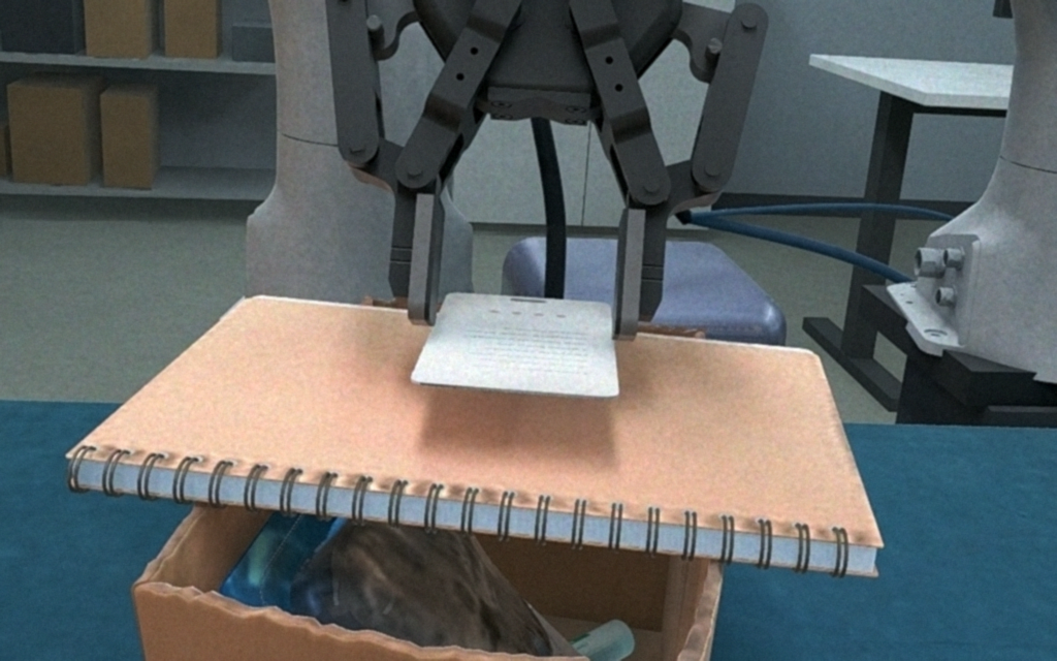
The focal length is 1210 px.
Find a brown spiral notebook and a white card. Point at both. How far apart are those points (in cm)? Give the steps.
Brown spiral notebook: pixel (767, 450), depth ≈ 35.7 cm
White card: pixel (473, 323), depth ≈ 38.6 cm
Offset across the image ≈ 9.5 cm
Depth offset = 38.6 - 35.7 = 2.9 cm
Straight-line distance = √(offset across the image² + depth offset²) = √(9.5² + 2.9²) = 9.9 cm
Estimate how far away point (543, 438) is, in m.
0.354
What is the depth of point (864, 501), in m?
0.329
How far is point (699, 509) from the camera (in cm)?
31.7
